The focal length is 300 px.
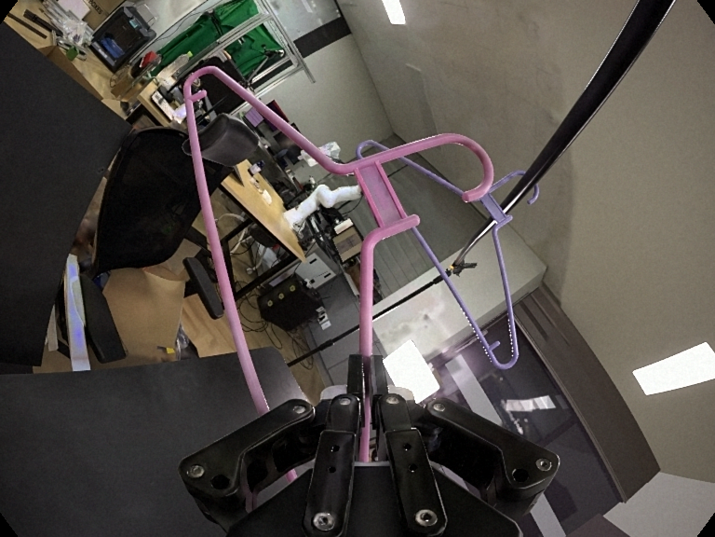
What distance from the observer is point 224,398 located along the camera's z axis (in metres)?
0.638

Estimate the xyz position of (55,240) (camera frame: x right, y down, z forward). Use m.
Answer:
(-0.622, -0.057, 0.386)

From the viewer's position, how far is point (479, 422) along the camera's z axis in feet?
0.314

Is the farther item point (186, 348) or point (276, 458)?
point (186, 348)

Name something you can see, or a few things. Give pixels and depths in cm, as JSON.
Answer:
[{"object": "purple clothes hanger", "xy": [492, 205], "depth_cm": 37.8}, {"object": "pink clothes hanger", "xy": [369, 168], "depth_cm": 18.4}, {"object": "clothes rack", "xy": [570, 130], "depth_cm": 21.8}]

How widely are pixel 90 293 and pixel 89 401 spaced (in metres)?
0.326

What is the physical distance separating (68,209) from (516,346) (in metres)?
0.830

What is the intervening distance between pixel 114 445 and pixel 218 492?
18.61 inches

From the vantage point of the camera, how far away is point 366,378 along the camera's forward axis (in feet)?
0.508

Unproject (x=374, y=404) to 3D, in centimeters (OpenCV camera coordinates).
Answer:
(0.7, 5.9, 12.0)

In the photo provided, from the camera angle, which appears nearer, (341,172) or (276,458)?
(276,458)

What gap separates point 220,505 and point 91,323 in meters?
0.697

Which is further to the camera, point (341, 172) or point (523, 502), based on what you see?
point (341, 172)

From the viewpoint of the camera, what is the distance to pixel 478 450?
0.289 feet

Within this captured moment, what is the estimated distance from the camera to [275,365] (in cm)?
96.6

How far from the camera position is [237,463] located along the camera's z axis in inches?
3.00

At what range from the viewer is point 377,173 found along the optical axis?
18.3 cm

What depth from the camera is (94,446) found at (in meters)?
0.267
